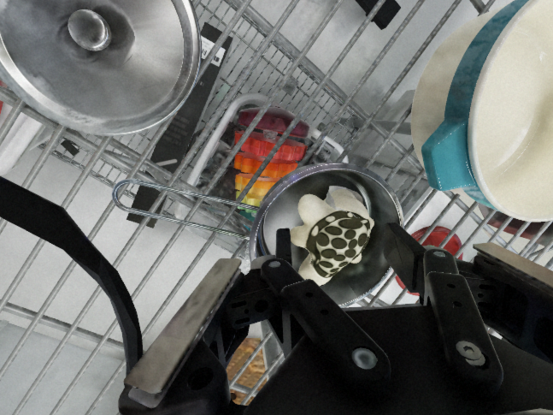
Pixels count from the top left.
The silver pot lid near (137, 40) vs point (415, 347), which is nearer the lens? Reply in plain English.

I'd say point (415, 347).

Point (473, 361) vs point (526, 210), which is nearer the lens? Reply in plain English.

I'd say point (473, 361).

Point (511, 61) vs point (113, 239), which is nearer the lens? Reply in plain English.

I'd say point (511, 61).

Point (198, 109) vs point (422, 169), which is nearer the lens? Reply in plain English.

I'd say point (422, 169).

